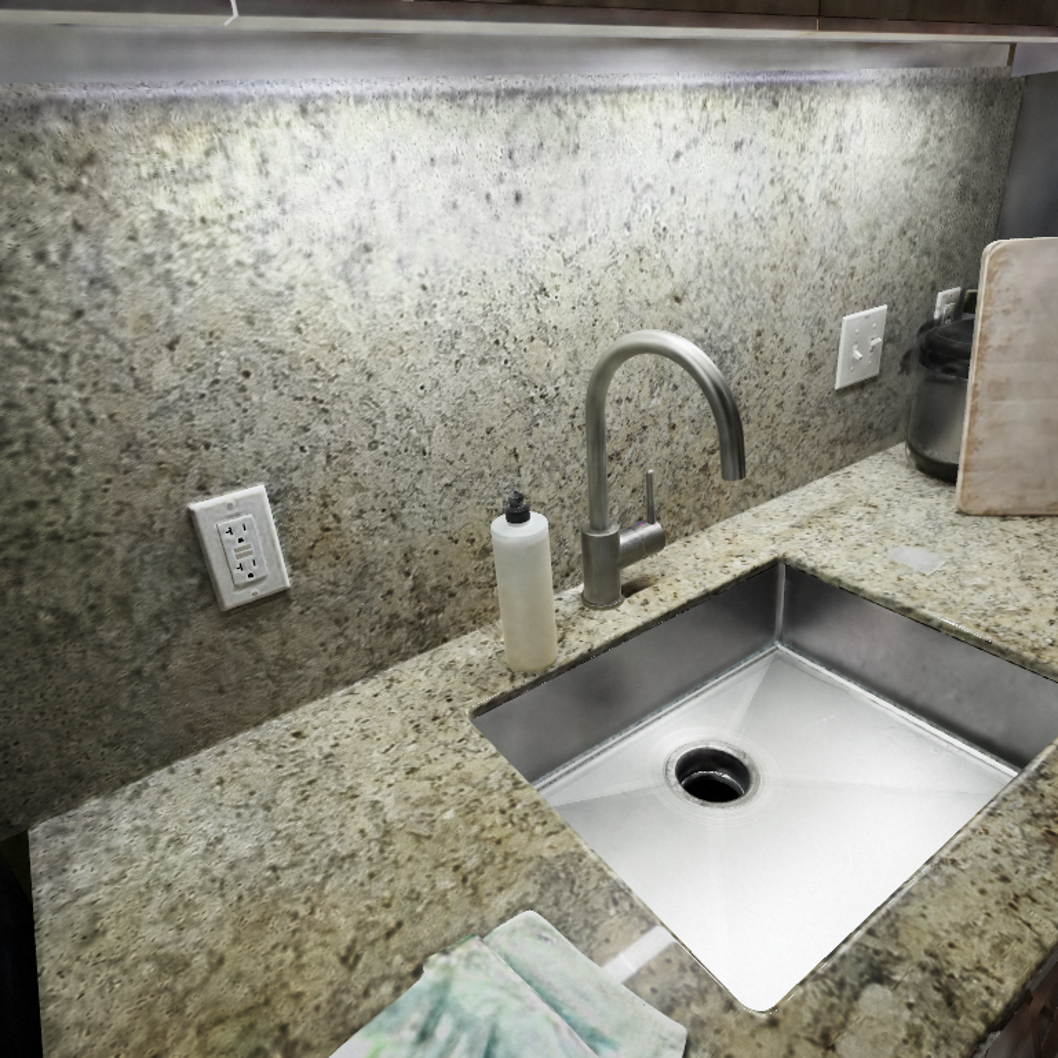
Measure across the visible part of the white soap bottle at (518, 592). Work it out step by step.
Actual size ≈ 5.9 cm
Edges: (498, 594), (552, 590)
Size in pixels = √((552 − 498)² + (594 − 590)²) = 54 px
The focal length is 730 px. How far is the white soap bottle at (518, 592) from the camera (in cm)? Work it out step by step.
Distance from the camera = focal length × actual size / size in pixels = 730 × 5.9 / 54 = 79.8 cm
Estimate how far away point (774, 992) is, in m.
0.647
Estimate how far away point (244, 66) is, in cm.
59.3
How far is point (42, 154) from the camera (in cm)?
52.4
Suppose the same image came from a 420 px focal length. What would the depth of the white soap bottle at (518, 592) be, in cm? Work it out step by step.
Distance from the camera = focal length × actual size / size in pixels = 420 × 5.9 / 54 = 45.9 cm
